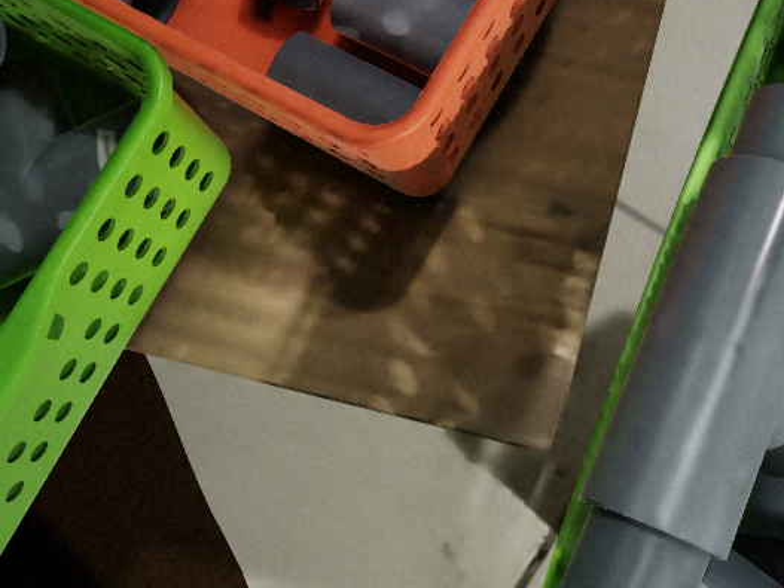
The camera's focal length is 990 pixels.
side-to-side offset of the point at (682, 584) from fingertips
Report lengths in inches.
Looks like 2.2 in to the right.

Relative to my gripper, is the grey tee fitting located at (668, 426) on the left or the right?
Looks like right.

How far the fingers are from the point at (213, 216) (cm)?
Distance is 28.8 cm.

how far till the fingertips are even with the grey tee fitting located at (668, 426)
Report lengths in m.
Still 0.111 m.

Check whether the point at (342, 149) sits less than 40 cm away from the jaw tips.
Yes

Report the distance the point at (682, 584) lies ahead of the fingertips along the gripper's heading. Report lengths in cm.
Around 8.9 cm to go.

